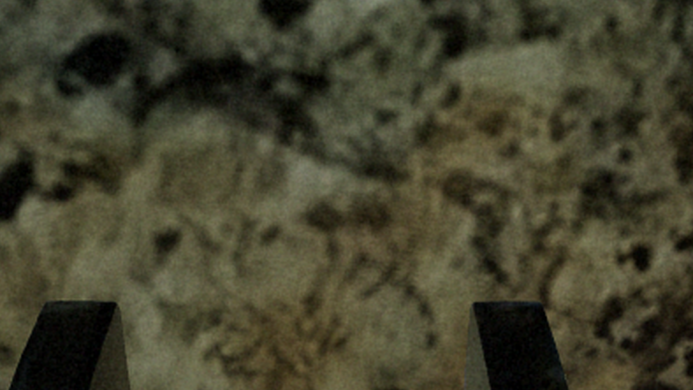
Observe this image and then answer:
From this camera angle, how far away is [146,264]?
18.1cm

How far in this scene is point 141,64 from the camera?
0.17 m

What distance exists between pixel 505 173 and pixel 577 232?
19 mm

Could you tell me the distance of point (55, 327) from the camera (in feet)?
0.34

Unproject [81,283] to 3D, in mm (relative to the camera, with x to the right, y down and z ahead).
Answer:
(-42, 14, 180)

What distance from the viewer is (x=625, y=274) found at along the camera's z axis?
0.674ft

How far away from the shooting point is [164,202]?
7.01 inches

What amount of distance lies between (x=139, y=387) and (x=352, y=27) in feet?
0.23

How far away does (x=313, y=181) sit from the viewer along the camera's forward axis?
18.3 cm

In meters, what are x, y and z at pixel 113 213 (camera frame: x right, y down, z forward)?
(-0.036, 0.003, 0.176)

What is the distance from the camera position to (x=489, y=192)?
0.19 meters

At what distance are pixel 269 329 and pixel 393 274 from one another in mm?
23

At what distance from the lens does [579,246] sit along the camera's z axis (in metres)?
0.20

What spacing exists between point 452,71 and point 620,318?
0.196ft

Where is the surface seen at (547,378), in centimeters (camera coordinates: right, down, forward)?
(1.8, 1.6, 10.0)

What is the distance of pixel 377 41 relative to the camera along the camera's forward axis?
177 millimetres

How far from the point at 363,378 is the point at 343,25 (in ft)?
0.21
